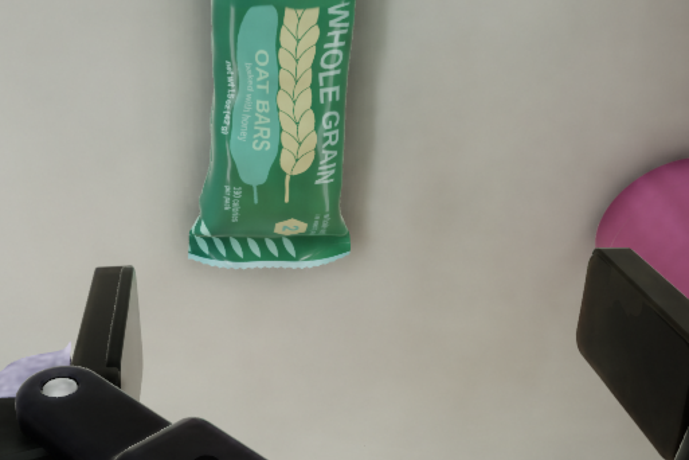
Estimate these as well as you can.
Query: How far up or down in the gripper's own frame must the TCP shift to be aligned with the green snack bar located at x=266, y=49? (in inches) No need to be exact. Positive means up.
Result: 1
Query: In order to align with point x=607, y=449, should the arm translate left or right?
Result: right
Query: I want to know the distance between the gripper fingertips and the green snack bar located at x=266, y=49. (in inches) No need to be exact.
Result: 4
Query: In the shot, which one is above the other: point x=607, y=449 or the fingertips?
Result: the fingertips
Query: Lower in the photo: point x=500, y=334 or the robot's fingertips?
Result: point x=500, y=334
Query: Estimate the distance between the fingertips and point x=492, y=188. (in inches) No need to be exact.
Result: 6
